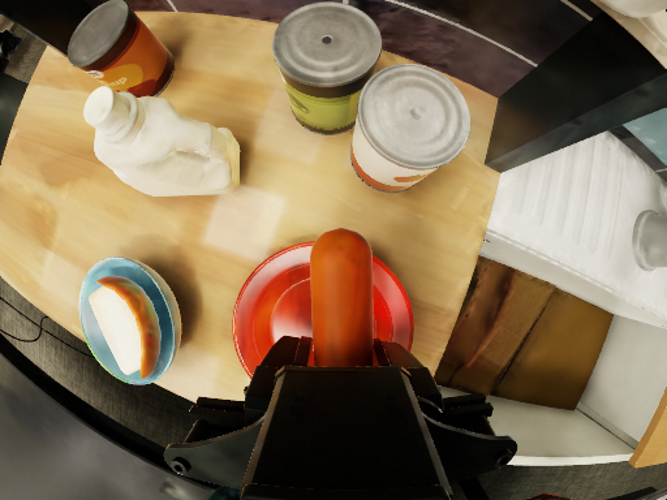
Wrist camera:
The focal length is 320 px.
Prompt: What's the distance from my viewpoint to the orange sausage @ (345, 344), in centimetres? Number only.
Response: 11.2

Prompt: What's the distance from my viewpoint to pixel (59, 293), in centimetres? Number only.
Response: 17.0

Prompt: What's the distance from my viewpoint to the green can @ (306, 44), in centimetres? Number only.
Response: 10.5

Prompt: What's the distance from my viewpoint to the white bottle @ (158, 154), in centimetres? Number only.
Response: 9.9

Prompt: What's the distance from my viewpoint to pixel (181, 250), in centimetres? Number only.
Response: 16.8

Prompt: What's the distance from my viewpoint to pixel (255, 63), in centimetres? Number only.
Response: 16.4

